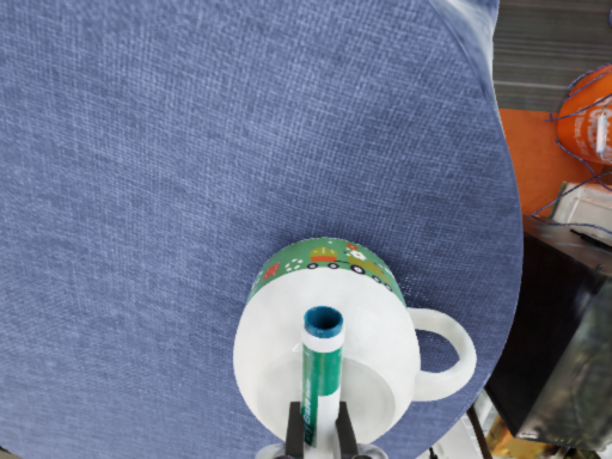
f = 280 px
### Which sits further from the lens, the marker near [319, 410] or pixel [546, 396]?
pixel [546, 396]

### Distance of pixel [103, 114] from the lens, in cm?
approximately 18.5 centimetres

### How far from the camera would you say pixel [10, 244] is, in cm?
approximately 22.6 centimetres

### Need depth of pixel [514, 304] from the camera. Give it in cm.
approximately 21.8 centimetres

